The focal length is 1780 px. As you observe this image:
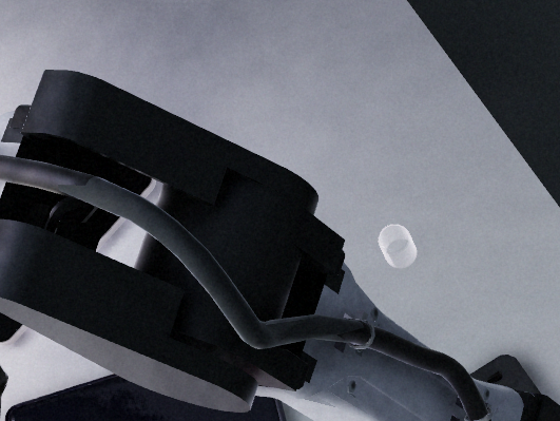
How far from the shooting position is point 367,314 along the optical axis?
2.400 ft

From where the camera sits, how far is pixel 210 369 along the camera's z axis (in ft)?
2.191

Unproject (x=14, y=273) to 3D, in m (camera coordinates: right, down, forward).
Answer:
(-0.095, 0.023, 0.640)

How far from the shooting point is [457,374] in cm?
78.4

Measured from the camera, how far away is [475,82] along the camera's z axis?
80.23 inches

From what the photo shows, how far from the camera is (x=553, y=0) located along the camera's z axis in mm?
2052

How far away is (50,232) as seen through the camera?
25.45 inches

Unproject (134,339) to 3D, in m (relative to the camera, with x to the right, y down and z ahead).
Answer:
(-0.054, 0.048, 0.656)

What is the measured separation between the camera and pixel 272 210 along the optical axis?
688mm

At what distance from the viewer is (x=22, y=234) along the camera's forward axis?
64.4cm

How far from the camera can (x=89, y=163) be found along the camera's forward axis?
696 millimetres

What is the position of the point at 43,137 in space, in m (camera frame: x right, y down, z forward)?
(-0.088, -0.027, 0.670)
